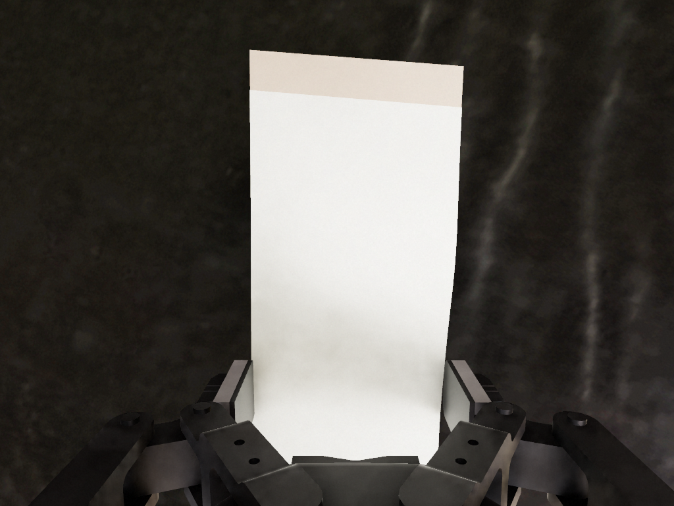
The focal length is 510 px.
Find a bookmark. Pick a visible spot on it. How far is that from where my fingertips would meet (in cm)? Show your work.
Where the fingertips would meet: at (349, 383), depth ≈ 19.3 cm
Bookmark: at (361, 222), depth ≈ 17.9 cm
Forward = object depth - fingertip depth = 17.9 - 19.3 = -1.4 cm
Right of the fingertips ≈ 0.4 cm
Down from the fingertips ≈ -6.0 cm
Total distance = sqrt(forward^2 + right^2 + down^2) = sqrt((-1.4)^2 + 0.4^2 + (-6.0)^2) = 6.2 cm
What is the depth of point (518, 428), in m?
0.14
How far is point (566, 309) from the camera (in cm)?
24.6
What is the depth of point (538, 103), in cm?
23.2
